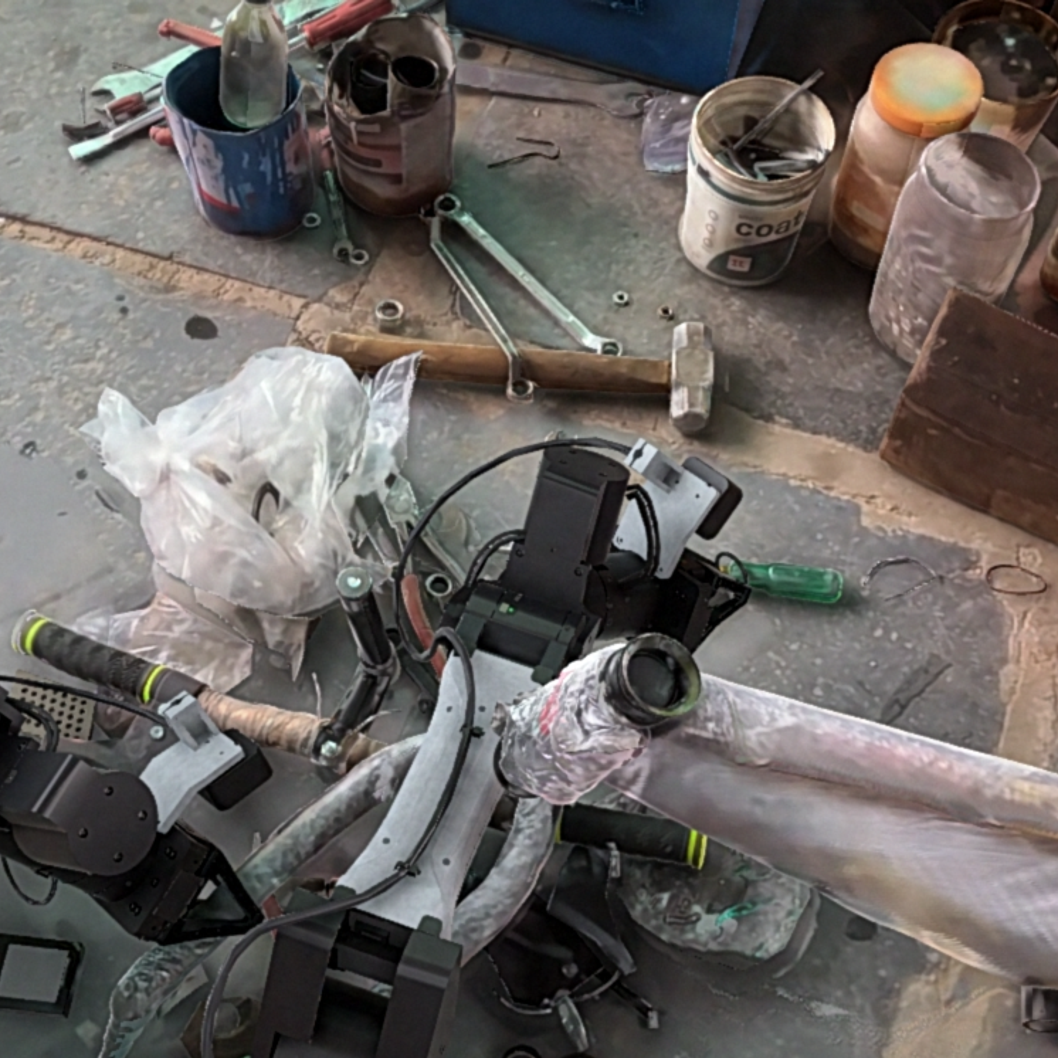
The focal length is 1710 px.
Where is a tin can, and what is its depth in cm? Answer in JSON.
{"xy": [246, 172], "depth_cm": 138.8}
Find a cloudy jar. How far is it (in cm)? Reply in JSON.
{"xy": [980, 229], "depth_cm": 128.3}
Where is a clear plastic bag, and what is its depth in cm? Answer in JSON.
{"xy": [274, 478], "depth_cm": 120.8}
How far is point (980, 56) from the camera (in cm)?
149.5
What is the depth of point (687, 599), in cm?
112.4
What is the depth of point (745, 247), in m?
1.42
